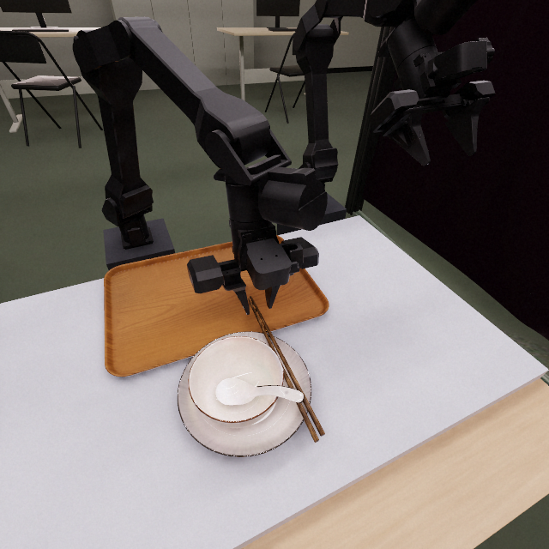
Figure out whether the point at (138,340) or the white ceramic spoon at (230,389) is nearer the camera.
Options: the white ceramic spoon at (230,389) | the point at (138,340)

the white ceramic spoon at (230,389)

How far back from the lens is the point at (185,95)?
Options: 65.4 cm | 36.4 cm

36.4 cm

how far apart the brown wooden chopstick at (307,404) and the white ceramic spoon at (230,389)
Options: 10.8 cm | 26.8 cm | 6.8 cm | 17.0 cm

10.8 cm

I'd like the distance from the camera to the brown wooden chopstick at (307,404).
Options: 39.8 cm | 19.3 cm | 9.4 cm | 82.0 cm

39.8 cm

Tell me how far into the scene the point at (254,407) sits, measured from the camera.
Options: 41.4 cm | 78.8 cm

41.4 cm

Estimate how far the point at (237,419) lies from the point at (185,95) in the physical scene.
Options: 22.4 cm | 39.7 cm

39.7 cm

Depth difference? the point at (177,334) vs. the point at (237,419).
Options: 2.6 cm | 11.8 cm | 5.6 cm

11.8 cm

